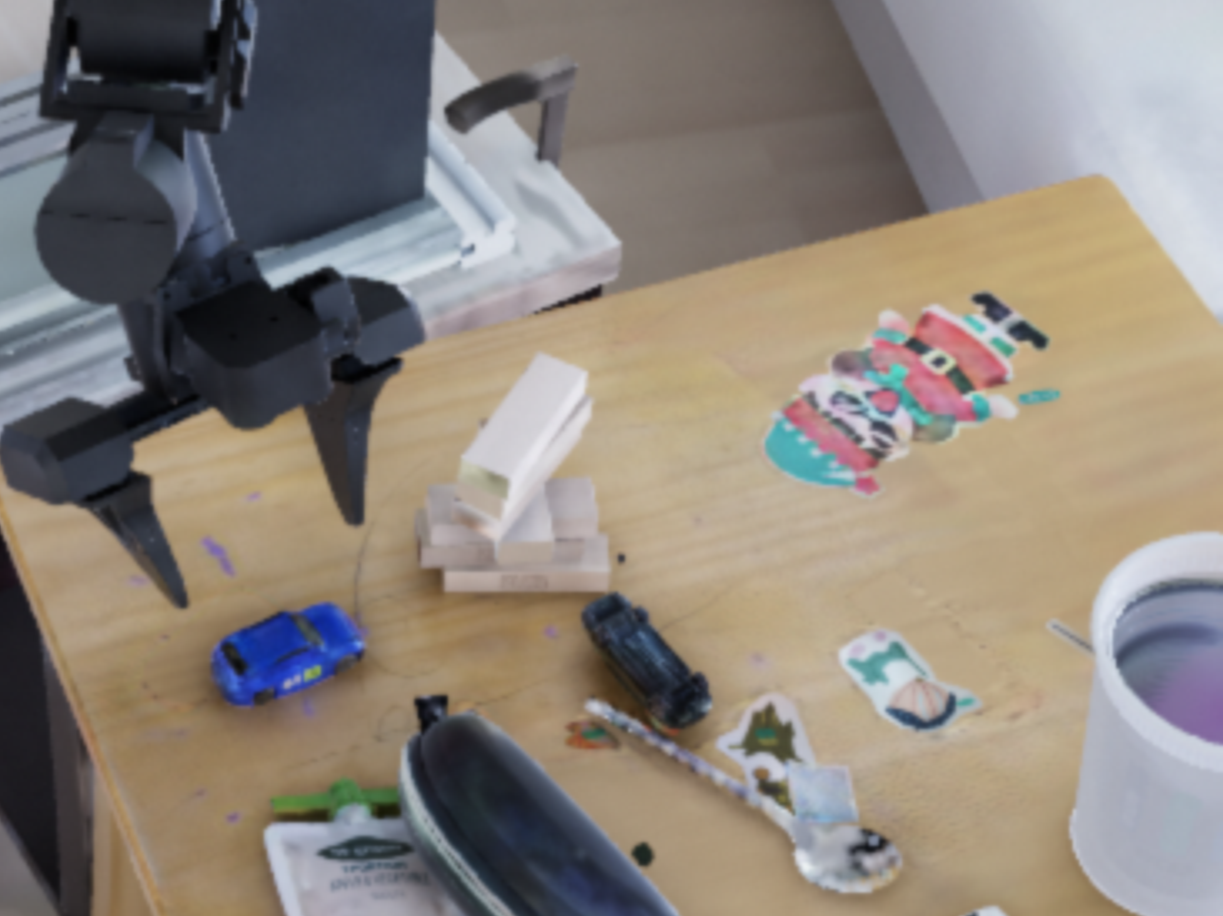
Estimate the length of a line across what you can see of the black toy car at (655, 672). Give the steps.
True size ≈ 7.5 cm
Edge pixels: (591, 601), (699, 721)
Size in the image = √((699 − 591)² + (721 − 601)²) = 161 px
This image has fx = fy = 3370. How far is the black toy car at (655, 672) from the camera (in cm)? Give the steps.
Depth = focal length × true size ÷ size in the image = 3370 × 7.5 ÷ 161 = 157.0 cm
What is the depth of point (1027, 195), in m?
1.738
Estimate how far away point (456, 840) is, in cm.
137.9
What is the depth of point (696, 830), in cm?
145.7
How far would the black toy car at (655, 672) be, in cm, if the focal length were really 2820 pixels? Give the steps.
Depth = focal length × true size ÷ size in the image = 2820 × 7.5 ÷ 161 = 131.4 cm
